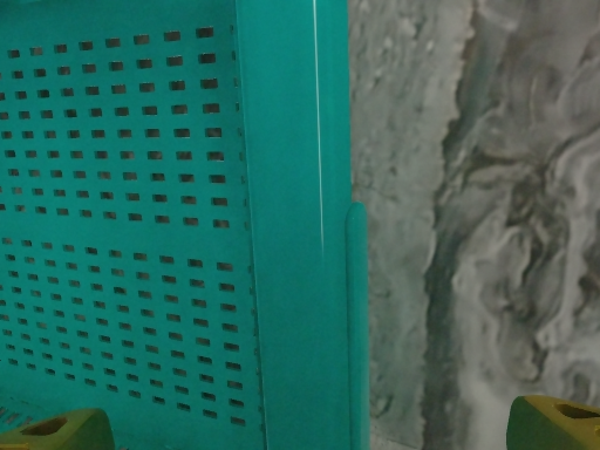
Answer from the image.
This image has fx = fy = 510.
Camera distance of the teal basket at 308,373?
3.1 inches.
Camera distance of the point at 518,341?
6.7 inches.
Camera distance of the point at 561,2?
5.6 inches.
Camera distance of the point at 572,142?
5.9 inches.
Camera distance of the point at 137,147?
8.5 inches.
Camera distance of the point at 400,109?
6.7 inches.
